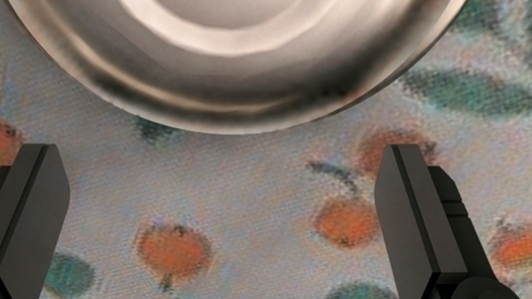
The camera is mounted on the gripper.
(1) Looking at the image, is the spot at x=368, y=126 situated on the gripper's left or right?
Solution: right
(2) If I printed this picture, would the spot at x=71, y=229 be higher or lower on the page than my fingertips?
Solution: lower
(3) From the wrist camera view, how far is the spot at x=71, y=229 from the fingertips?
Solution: 0.074 m
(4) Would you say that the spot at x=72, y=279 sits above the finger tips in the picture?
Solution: no
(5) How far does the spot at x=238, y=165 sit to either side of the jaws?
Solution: right: 0.004 m
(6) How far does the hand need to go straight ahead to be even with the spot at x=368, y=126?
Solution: 0.020 m
